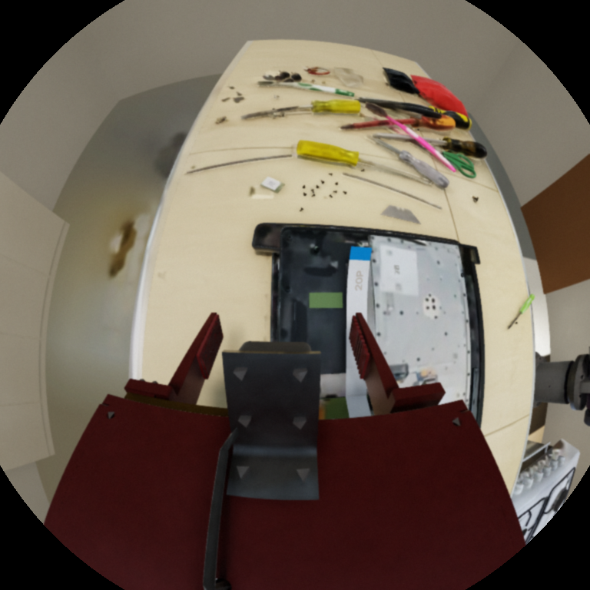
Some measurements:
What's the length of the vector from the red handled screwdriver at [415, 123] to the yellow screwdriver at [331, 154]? 210 mm
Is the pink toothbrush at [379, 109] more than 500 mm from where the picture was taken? nope
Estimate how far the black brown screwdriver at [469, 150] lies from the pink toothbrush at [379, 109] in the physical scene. 184 mm
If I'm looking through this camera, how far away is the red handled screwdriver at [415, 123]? 298 mm
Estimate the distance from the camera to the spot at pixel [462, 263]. 230 mm
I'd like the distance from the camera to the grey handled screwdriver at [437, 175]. 266 mm
